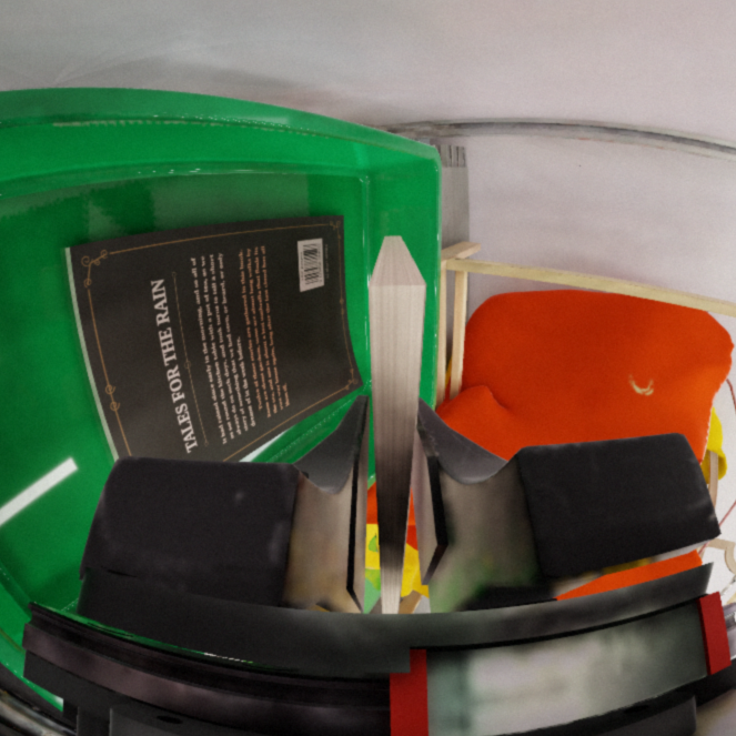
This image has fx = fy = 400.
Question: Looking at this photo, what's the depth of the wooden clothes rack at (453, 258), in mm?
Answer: 463 millimeters.

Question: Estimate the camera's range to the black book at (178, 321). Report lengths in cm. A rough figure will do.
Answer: 19 centimeters.

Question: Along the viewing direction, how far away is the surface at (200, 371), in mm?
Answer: 212 millimeters.

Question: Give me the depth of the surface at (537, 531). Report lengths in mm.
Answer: 29 millimeters.

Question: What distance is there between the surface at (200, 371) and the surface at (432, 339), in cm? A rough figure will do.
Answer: 21 centimeters.

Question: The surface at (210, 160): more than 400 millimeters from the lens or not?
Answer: No.

